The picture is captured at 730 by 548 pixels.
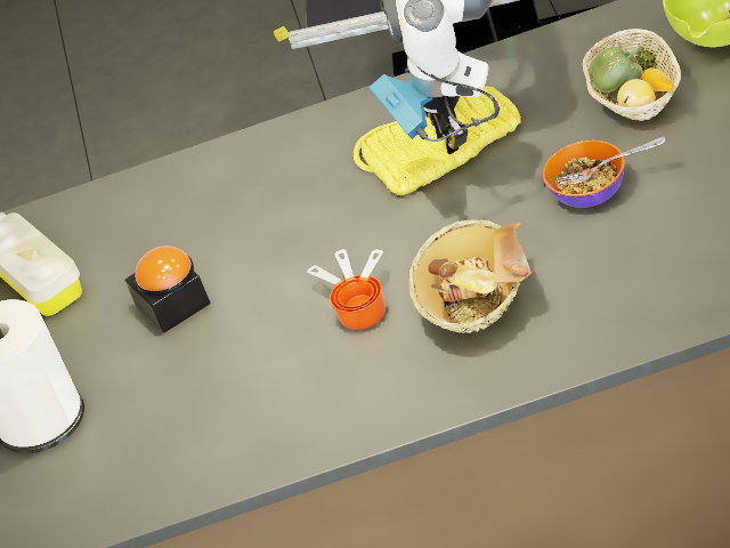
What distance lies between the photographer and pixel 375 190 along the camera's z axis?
4.55 m

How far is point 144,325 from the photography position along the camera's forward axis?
4437 millimetres

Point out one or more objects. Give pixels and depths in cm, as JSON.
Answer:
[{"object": "black box", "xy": [163, 297], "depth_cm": 437.2}, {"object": "red measuring cups", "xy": [362, 311], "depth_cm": 425.3}]

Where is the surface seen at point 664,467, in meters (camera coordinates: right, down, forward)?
(0.527, 0.340, 4.456)

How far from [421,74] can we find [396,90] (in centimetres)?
7.2

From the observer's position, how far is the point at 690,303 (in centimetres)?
412.9

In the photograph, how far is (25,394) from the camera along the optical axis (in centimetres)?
418.6

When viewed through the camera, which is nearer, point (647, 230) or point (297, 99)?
point (647, 230)

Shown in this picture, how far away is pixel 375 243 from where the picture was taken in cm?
443.9

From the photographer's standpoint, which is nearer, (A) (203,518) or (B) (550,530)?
(A) (203,518)

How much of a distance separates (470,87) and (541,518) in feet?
2.57

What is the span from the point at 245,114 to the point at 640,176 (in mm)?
2065

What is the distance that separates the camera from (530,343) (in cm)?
415.7

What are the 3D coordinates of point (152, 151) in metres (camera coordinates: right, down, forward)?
(-0.528, -0.304, 6.279)

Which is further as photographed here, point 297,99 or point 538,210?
point 297,99

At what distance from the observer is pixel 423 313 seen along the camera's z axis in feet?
13.71

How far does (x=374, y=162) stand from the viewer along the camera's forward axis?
4559 mm

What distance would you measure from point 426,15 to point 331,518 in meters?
0.88
